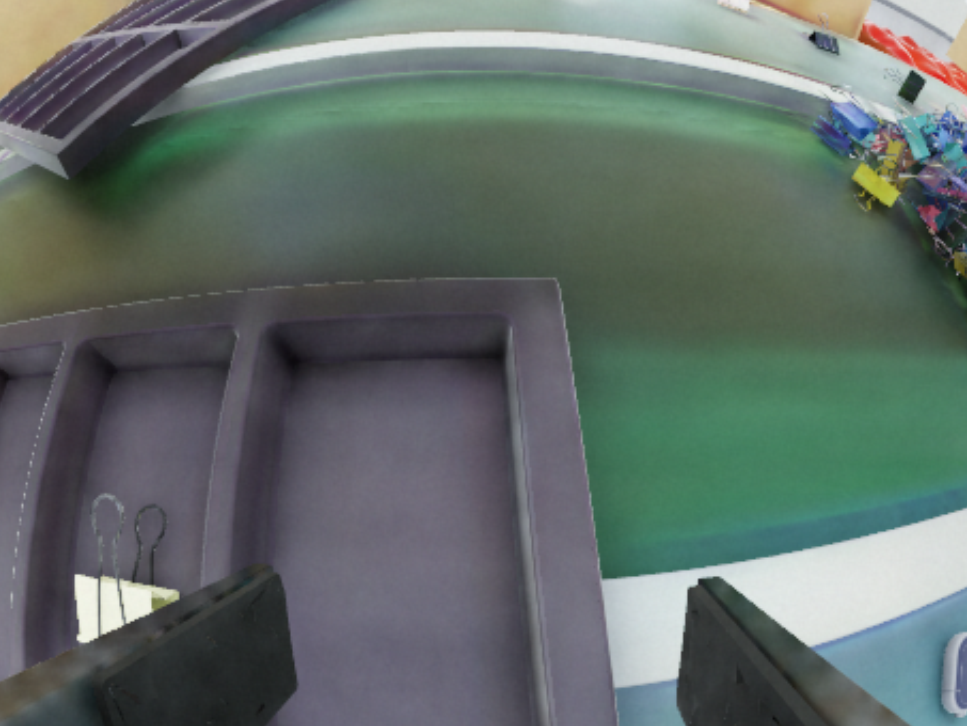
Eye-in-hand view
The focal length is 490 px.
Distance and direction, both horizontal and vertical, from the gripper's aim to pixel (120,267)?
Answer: 10.7 inches left; 5.2 inches up
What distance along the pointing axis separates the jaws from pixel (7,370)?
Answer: 3.3 inches
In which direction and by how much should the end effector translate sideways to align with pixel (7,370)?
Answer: 11.6 inches left
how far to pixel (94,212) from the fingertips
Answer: 17.3 inches
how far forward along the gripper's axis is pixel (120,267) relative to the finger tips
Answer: 6.3 inches
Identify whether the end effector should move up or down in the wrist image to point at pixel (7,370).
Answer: up
